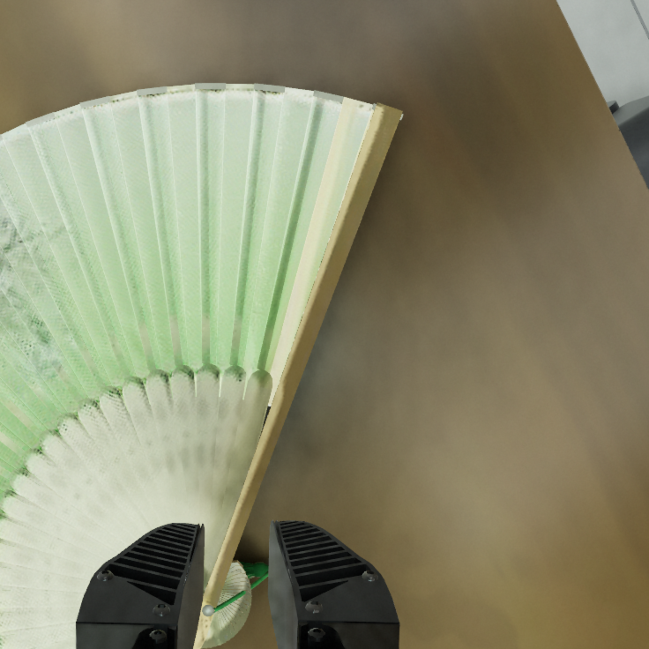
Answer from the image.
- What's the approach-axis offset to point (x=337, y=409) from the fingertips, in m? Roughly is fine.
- around 0.08 m
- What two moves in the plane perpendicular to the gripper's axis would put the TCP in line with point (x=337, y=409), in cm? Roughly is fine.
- 4 cm to the right / 3 cm up
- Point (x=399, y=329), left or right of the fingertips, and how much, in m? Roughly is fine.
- 0.07 m to the right
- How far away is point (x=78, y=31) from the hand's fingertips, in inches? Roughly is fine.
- around 8 in
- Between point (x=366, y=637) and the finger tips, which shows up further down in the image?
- point (x=366, y=637)
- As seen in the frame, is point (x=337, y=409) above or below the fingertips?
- above
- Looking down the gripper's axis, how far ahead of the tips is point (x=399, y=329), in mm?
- around 76 mm
